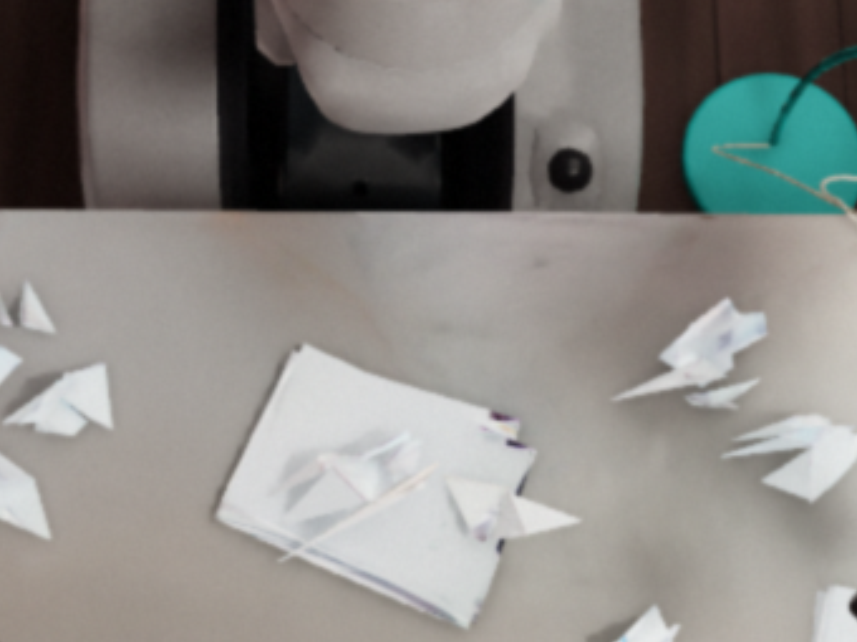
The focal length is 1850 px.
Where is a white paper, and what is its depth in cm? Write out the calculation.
Position in the image: (361, 479)
Edge pixels: (285, 516), (420, 446)
Size in pixels = sqrt((420 - 285)^2 + (516 - 446)^2) = 152 px
Actual size ≈ 12.0 cm
Distance = focal length * actual size / size in pixels = 1850 * 12.0 / 152 = 146.1 cm
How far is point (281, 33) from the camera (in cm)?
145.9
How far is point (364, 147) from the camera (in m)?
2.02
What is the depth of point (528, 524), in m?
1.42
